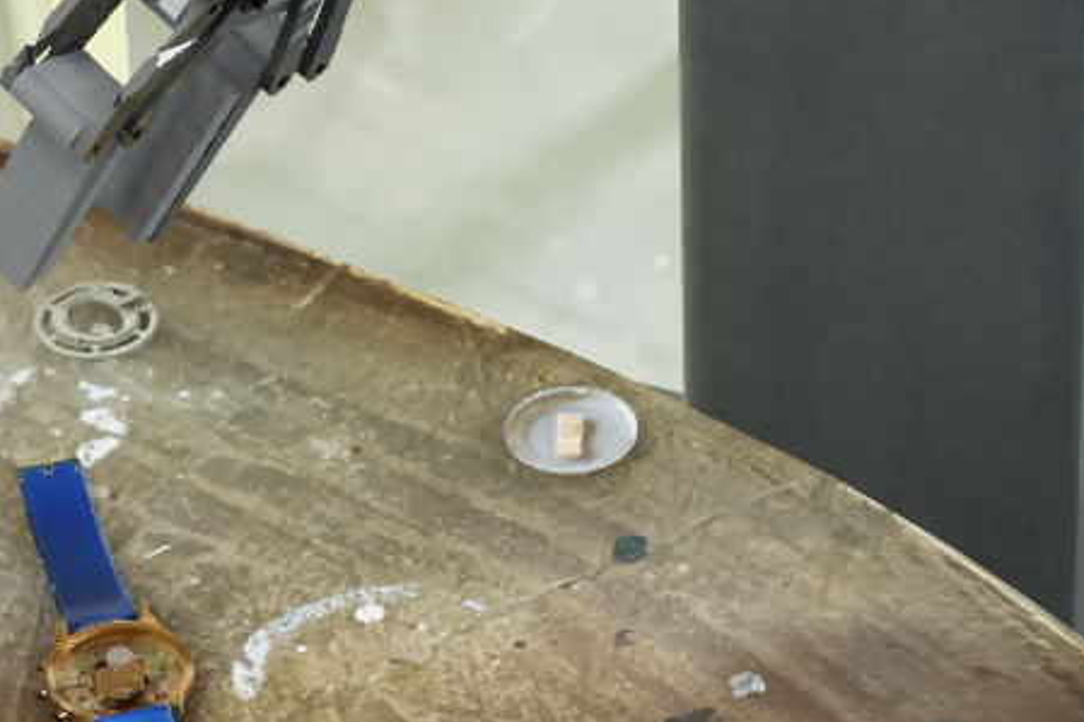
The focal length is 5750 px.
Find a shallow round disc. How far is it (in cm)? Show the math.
Position in the image: (607, 435)
Endpoints: (504, 429), (637, 429)
Size in the image = 637 - 504 = 133 px
Actual size ≈ 3.6 cm
Distance = focal length × actual size / size in the image = 5750 × 3.6 / 133 = 155.6 cm
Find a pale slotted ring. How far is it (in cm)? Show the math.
Position in the image: (59, 319)
Endpoints: (31, 321), (159, 321)
Size in the image = 159 - 31 = 128 px
Actual size ≈ 3.6 cm
Distance = focal length × actual size / size in the image = 5750 × 3.6 / 128 = 161.7 cm
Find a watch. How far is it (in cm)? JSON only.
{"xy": [71, 559], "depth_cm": 153.2}
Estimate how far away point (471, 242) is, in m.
3.339
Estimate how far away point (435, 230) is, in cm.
335.2
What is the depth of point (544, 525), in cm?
153.0
